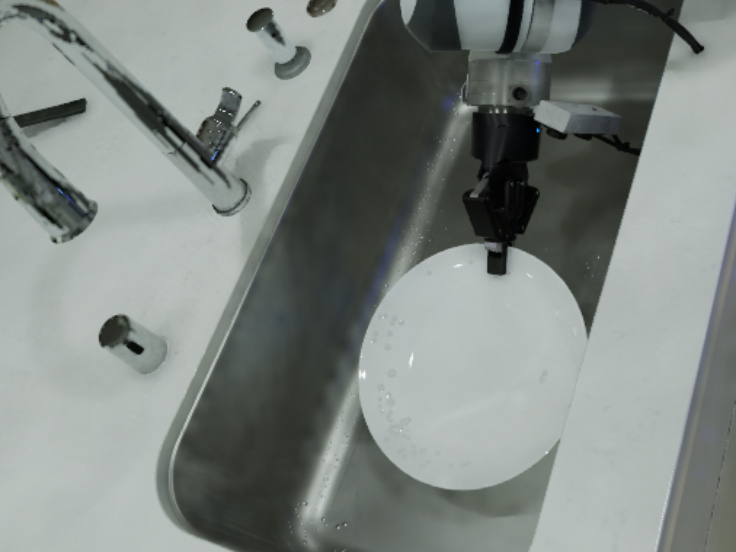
Operator: Which is more close to camera, the point at x=576, y=32 or the white plate at x=477, y=337?
Robot: The point at x=576, y=32, it seems.
Operator: camera to the chrome soap dispenser stem at x=264, y=26 distance pls
Robot: Roughly 1074 mm.
Operator: How far is it from the white plate at x=477, y=337 over to the chrome air gap cap at x=147, y=356?
Robot: My estimate is 356 mm.
Operator: Which is the far one, the chrome air gap cap at x=147, y=356 or the point at x=640, y=501?
Robot: That would be the chrome air gap cap at x=147, y=356.
Operator: How far from the camera would you say the point at x=473, y=520 is?
Robot: The point at x=473, y=520 sits about 983 mm away.
Operator: the depth at the point at x=704, y=286?
Robot: Looks like 739 mm.
